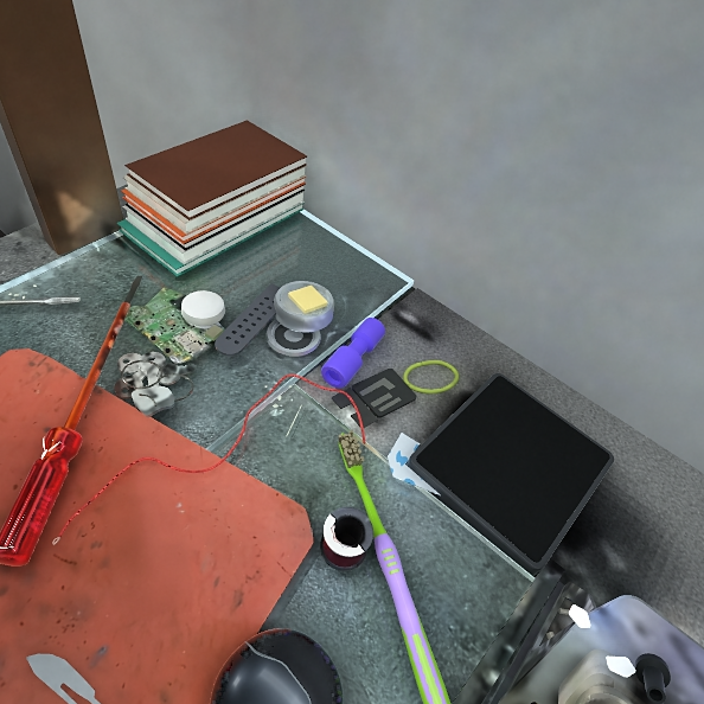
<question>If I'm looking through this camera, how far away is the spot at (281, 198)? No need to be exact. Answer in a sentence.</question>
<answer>It's about 53 cm away.</answer>
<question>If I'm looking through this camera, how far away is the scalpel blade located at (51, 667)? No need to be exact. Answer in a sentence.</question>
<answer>It's about 27 cm away.</answer>
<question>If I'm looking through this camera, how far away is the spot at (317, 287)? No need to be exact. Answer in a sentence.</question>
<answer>It's about 46 cm away.</answer>
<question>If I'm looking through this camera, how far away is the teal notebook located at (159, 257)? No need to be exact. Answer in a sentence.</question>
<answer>It's about 48 cm away.</answer>
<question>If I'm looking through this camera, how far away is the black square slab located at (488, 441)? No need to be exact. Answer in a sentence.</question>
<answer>It's about 40 cm away.</answer>
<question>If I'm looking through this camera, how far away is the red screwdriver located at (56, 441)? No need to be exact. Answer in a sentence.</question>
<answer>It's about 33 cm away.</answer>
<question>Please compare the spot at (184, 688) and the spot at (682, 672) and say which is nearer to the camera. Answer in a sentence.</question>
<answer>The spot at (682, 672) is the nearer one.</answer>
